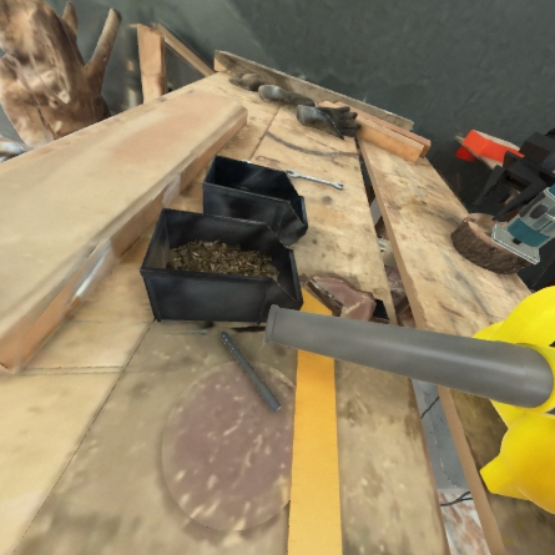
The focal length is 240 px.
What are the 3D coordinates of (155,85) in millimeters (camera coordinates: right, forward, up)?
(-673, 1461, 1070)

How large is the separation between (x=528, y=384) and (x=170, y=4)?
197.0 cm

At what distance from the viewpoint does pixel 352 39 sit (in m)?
1.28

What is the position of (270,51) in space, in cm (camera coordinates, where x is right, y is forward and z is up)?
(-2.8, 137.0, 120.6)

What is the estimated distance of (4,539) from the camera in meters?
0.14

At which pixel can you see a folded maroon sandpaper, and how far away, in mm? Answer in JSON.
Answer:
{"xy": [338, 289], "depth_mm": 315}

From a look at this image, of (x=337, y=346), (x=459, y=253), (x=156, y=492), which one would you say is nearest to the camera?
(x=337, y=346)

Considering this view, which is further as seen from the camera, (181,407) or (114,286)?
(114,286)

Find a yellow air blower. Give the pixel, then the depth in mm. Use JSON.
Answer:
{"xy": [526, 372], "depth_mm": 129}

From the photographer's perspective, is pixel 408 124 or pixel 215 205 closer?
pixel 215 205

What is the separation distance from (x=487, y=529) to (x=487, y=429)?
86mm

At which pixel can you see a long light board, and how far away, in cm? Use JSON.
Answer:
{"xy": [75, 230], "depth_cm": 25.3}

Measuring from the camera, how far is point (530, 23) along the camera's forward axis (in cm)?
113.2

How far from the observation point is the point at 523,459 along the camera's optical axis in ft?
0.56

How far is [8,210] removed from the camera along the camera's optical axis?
0.25 meters

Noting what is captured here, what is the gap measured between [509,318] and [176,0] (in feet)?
6.28

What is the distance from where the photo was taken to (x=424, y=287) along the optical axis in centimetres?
38.5

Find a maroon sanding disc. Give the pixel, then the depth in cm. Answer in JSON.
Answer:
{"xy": [205, 434], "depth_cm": 19.2}

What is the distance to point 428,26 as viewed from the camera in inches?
47.29

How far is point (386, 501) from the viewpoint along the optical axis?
18.4cm

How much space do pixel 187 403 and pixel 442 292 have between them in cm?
40.0
